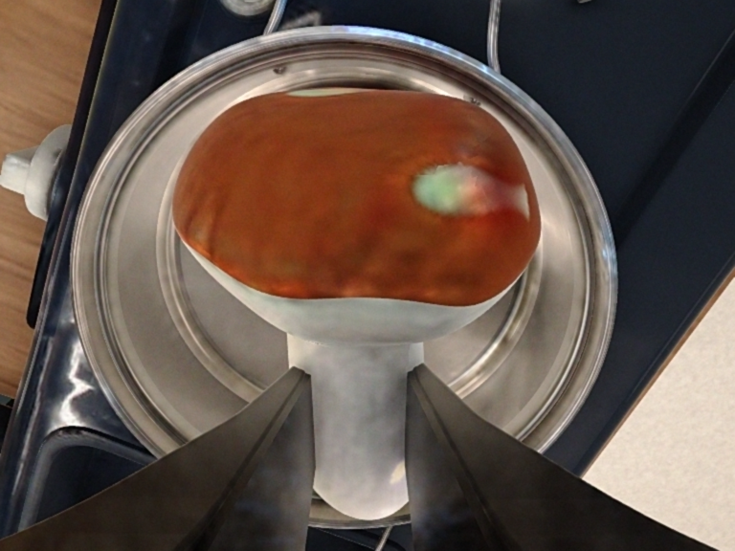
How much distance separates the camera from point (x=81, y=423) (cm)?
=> 15.5 cm
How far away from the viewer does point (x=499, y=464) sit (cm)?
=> 5.5 cm
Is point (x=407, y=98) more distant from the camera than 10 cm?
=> nope
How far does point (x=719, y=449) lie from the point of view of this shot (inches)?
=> 40.6 in
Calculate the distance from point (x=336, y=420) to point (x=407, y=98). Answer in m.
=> 0.053 m
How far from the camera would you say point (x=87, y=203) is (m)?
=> 0.095 m
